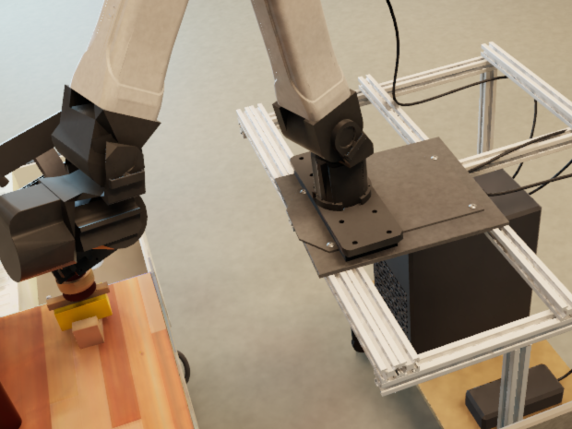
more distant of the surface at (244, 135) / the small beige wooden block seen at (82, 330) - The surface at (244, 135)
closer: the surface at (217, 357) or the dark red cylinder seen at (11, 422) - The dark red cylinder seen at (11, 422)
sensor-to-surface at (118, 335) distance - 88 centimeters
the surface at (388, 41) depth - 257 centimeters
